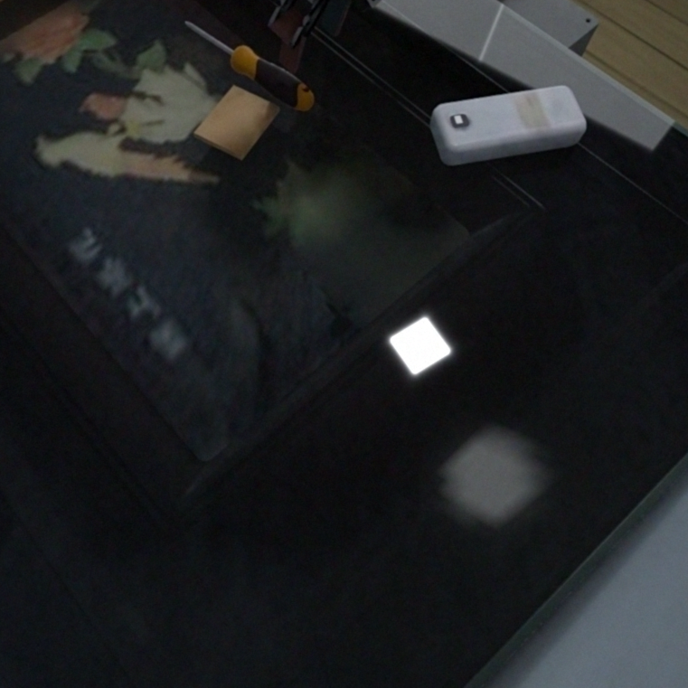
For this image, determine the depth of pixel <447, 157>. Measure in millimeters. That's 634 millimetres.
For this image, determine the depth of the small light wooden block @ <251, 115>. Measure in millimeters. That's 651 millimetres.
For this image, determine the depth of pixel <651, 71>. Measure in millimeters. That's 1847 millimetres.
